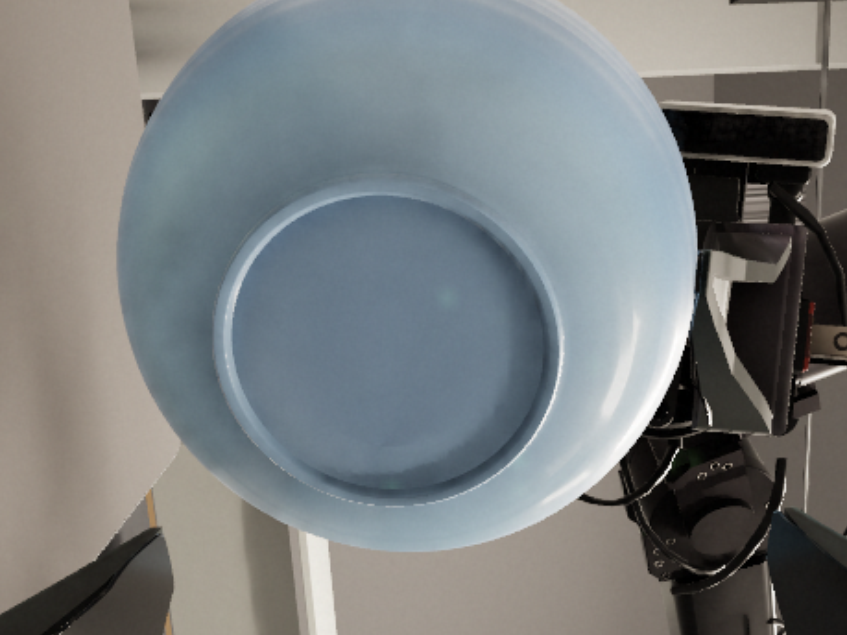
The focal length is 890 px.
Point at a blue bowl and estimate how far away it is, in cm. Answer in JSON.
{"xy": [501, 209], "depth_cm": 15.4}
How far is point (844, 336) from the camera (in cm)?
26.1
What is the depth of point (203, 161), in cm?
15.9
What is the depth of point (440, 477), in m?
0.174
